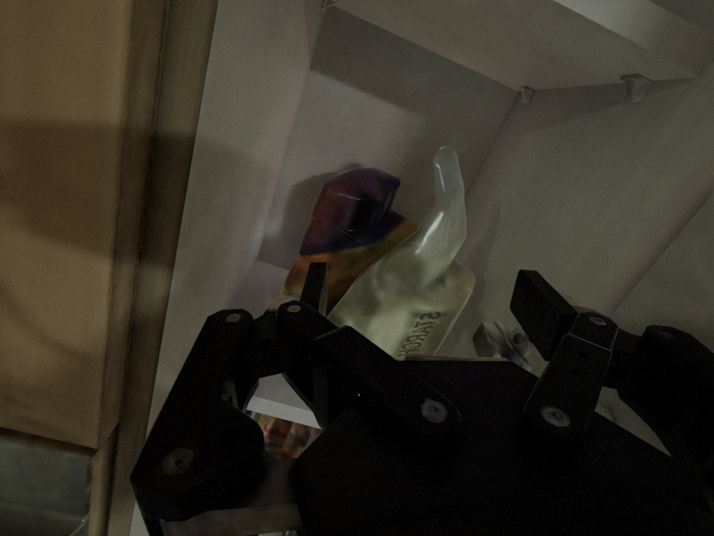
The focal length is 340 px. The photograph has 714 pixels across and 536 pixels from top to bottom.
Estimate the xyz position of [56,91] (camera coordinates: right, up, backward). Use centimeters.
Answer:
(-10.5, 6.2, -12.0)

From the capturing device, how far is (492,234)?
0.334 metres

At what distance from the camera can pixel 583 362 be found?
0.088m

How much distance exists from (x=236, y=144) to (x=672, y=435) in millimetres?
229

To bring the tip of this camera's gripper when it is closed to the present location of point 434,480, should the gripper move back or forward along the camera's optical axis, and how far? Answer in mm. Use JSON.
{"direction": "back", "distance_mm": 106}

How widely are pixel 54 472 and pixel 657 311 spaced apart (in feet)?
1.095

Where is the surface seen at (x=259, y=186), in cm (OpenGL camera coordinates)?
(-9.0, 7.4, -31.5)

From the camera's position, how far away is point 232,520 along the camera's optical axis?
67 millimetres

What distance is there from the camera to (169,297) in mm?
181

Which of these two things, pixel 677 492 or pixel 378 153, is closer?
pixel 677 492

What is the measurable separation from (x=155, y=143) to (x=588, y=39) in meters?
0.230

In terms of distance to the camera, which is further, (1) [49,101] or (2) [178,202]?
(2) [178,202]

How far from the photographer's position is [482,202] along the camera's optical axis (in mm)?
379

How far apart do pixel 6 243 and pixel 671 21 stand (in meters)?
0.323

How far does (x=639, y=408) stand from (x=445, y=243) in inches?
6.18

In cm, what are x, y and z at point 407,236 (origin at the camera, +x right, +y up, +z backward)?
(5.2, 3.3, -35.3)

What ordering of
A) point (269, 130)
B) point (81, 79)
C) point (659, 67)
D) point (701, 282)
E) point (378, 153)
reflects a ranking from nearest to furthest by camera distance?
point (81, 79), point (701, 282), point (659, 67), point (269, 130), point (378, 153)

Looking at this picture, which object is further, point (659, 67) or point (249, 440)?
point (659, 67)

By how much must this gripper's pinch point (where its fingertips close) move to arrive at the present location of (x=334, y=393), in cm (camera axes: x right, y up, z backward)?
(-3.6, -3.3, 7.3)

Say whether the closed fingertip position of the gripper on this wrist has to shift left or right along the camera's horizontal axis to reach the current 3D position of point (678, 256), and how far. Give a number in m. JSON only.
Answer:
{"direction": "right", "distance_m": 0.115}

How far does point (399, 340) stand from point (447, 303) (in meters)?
0.048

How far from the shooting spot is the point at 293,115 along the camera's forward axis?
14.42 inches

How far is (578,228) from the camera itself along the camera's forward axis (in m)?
0.228

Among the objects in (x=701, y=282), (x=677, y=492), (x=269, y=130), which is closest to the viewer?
(x=677, y=492)

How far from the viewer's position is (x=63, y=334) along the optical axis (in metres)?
0.165

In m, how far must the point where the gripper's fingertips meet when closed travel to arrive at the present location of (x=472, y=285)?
0.139

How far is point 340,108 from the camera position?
390 millimetres
